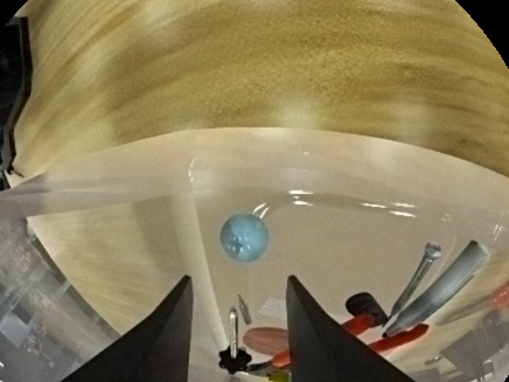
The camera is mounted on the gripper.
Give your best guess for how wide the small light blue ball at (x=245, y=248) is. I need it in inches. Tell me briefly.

The small light blue ball at (x=245, y=248): about 0.9 inches.

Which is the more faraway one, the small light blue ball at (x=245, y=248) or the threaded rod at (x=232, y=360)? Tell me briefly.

the threaded rod

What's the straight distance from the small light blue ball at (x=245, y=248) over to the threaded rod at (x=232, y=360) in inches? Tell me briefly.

Around 6.6 inches, point to point.

